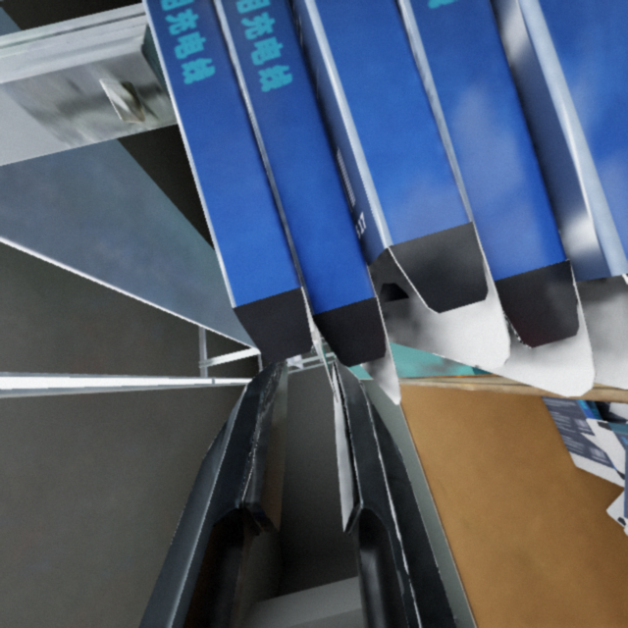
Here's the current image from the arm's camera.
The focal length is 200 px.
The TCP must translate sideways to align with point column 174, row 45, by 0.030 m left.
Lining my fingers up with point column 284, row 25 takes a sideways move of 0.004 m left.
Point column 174, row 45 has a depth from the camera of 0.045 m.
Counting only the direction the gripper points, point column 284, row 25 is ahead of the jaw tips by 0.010 m.
